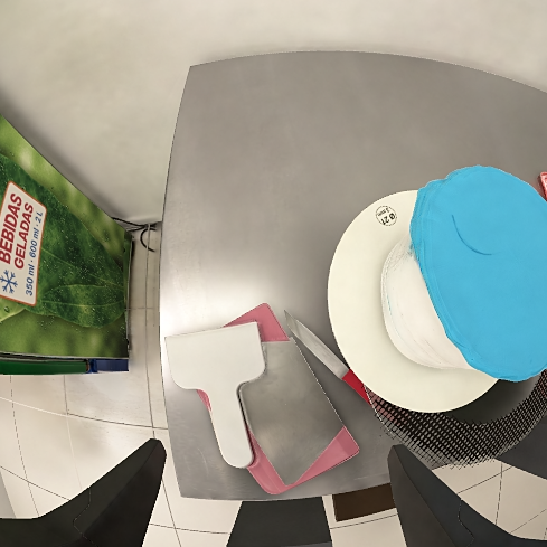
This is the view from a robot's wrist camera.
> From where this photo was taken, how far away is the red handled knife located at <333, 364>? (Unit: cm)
~30.3 centimetres
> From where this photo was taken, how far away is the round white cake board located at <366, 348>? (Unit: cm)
~21.2 centimetres
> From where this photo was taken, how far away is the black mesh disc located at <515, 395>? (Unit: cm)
~18.9 centimetres
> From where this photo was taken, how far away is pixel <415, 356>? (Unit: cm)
~19.5 centimetres
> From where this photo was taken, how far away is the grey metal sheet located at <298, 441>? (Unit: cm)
~28.1 centimetres
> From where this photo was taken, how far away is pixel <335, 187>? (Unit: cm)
~36.8 centimetres
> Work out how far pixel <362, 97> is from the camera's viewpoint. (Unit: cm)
~41.8 centimetres
